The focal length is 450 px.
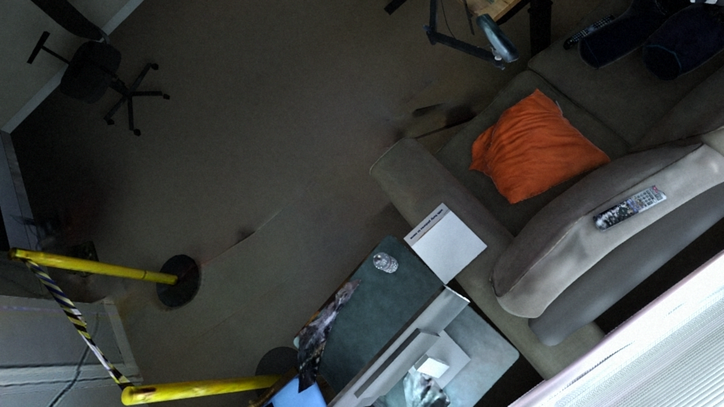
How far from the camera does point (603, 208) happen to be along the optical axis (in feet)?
4.182

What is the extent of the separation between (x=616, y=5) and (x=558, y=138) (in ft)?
2.342

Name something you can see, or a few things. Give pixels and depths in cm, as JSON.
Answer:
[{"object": "navy bolster pillow", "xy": [690, 42], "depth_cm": 151.6}, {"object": "orange pillow", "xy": [536, 130], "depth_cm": 168.5}, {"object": "flat screen", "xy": [387, 368], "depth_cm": 130.8}, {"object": "sofa cushion", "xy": [552, 250], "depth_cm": 128.5}, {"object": "remote", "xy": [645, 200], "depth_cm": 123.6}, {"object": "book", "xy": [452, 245], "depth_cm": 157.4}]

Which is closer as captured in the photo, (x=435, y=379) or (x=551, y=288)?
(x=551, y=288)

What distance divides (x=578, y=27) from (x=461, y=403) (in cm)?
163.3

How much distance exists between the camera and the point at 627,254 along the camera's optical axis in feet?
4.447

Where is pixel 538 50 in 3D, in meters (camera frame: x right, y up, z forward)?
(0.809, 0.702, 2.042)

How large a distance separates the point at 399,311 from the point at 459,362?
0.288 metres

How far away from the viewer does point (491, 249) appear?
1.529 m

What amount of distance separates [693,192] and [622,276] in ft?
1.004

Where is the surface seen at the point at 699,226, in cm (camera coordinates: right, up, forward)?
(99.6, -6.8, 131.4)

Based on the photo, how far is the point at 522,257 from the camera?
1352 millimetres

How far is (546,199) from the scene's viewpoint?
5.789 ft

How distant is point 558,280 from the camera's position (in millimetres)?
1268

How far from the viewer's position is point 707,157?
1218 millimetres

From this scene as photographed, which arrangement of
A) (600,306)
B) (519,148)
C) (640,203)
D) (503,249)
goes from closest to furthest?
(640,203)
(600,306)
(503,249)
(519,148)

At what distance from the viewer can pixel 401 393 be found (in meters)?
1.629

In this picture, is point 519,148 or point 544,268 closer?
point 544,268
